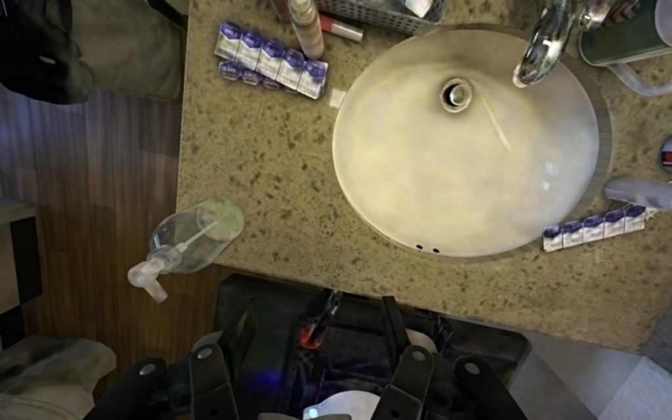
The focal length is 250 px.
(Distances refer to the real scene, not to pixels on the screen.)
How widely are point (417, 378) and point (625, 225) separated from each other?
516mm

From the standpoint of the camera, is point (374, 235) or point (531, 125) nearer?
point (374, 235)

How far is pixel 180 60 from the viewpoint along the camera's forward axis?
3.589 ft

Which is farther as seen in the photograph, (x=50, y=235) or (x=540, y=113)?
(x=50, y=235)

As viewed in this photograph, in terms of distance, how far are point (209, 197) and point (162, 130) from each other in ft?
3.509

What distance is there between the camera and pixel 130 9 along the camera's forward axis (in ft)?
2.598

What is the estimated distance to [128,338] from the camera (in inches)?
59.60

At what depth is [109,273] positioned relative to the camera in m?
1.394

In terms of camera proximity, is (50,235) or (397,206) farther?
(50,235)

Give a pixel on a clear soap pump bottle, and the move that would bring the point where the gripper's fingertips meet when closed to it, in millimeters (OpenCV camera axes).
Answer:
[205,237], offset (-145, -24, 139)

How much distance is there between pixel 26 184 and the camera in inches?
49.64

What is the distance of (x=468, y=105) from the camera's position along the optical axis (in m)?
0.498

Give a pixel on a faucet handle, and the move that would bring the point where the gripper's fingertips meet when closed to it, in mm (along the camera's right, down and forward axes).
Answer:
(591, 10), offset (238, -235, 66)

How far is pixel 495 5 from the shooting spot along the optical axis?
322 millimetres

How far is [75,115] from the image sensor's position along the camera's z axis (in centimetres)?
116.9

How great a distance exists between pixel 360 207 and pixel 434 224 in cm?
16.9

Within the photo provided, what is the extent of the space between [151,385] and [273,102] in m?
0.345

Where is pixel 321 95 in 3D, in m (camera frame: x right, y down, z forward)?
(-0.021, -0.163, 0.353)

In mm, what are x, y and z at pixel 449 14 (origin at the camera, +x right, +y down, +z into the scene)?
(149, -257, 325)
